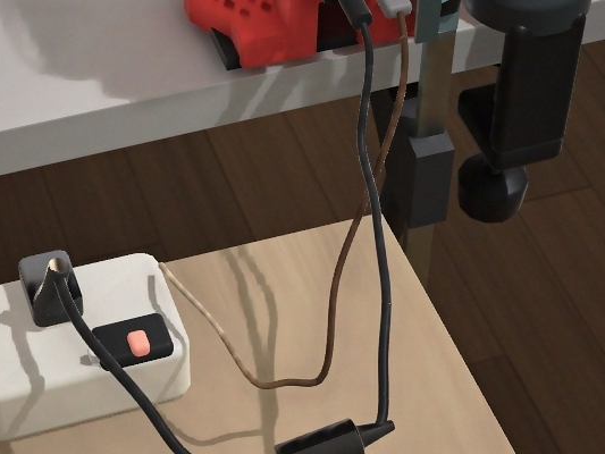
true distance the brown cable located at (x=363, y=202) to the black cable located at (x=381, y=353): 8.2 cm
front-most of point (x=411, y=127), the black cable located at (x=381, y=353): the black cable located at (x=381, y=353)
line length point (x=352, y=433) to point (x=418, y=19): 18.8 cm
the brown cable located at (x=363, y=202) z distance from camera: 68.2 cm
